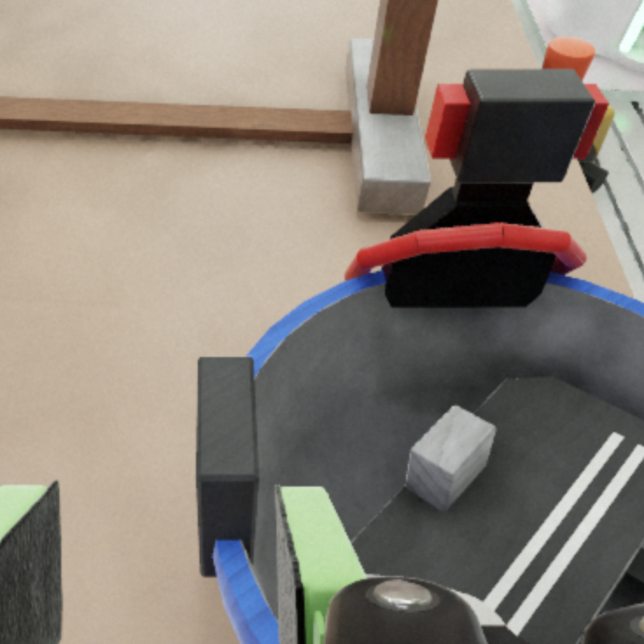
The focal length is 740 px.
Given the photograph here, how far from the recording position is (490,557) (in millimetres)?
191

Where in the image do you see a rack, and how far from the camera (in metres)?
(408,16), 0.376 metres

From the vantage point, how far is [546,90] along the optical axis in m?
0.189

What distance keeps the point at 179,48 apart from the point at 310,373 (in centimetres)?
34.8

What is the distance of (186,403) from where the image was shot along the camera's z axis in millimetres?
293

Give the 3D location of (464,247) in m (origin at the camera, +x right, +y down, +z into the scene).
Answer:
(0.038, -0.020, 0.210)

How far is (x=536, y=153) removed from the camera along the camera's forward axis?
7.72 inches

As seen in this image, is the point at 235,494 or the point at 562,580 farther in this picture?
the point at 562,580

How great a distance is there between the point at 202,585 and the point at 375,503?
0.066m

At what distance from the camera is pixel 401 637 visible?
0.173 ft

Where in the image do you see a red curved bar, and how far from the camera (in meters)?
[567, 256], 0.223 meters

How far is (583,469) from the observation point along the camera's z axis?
0.214 meters

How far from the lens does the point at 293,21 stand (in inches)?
21.23

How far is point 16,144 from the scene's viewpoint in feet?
1.335

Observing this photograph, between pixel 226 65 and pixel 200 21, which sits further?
pixel 200 21

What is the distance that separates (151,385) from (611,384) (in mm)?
168

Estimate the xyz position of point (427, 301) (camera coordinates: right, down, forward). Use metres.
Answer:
(0.032, -0.006, 0.239)

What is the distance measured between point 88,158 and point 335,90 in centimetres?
16.5

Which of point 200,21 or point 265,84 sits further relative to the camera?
point 200,21
